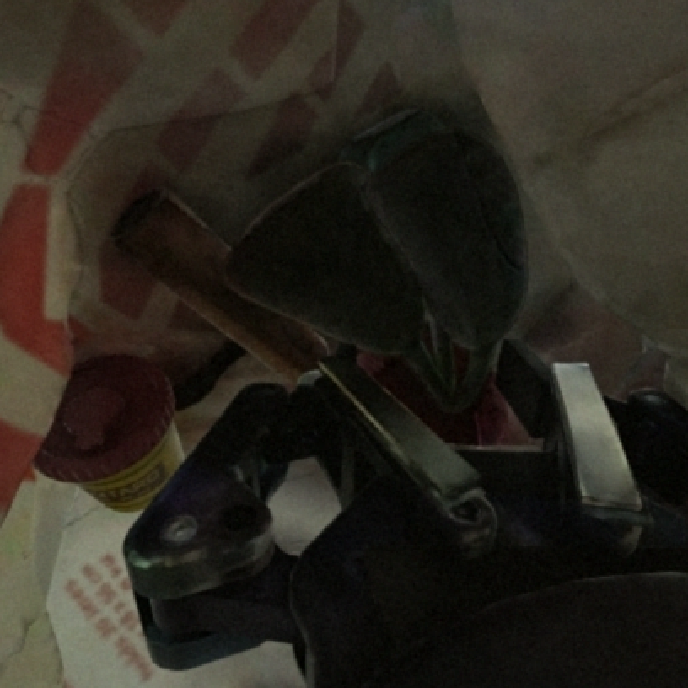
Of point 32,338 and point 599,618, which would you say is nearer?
point 599,618

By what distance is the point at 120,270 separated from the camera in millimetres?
150

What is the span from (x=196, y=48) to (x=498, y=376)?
14.6cm

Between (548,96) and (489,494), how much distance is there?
8.0cm

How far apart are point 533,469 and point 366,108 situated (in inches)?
4.83

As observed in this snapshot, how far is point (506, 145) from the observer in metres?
0.094

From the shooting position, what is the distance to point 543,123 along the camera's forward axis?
8.2cm

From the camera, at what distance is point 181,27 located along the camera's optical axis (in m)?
0.077

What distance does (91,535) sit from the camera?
21.0 centimetres

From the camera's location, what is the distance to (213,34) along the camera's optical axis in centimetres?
8.3

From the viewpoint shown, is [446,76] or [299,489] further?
[299,489]

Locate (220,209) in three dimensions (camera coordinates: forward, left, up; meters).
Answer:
(0.146, 0.044, 0.048)

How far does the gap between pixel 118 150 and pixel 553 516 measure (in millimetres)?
150

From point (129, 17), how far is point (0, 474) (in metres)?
0.104

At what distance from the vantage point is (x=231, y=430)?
0.100 m

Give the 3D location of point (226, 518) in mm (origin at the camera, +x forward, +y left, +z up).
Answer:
(75, 21, -31)

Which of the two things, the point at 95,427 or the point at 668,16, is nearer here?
the point at 668,16

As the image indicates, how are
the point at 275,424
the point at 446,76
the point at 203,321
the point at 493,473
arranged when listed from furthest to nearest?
the point at 203,321 > the point at 446,76 > the point at 275,424 > the point at 493,473

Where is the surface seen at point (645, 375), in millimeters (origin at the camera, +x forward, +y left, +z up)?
(138, -103, -10)

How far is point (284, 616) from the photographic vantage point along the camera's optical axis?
7.1cm

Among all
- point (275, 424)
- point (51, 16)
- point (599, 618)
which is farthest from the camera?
point (275, 424)

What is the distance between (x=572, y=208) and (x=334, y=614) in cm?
9.1

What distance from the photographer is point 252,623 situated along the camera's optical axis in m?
0.073
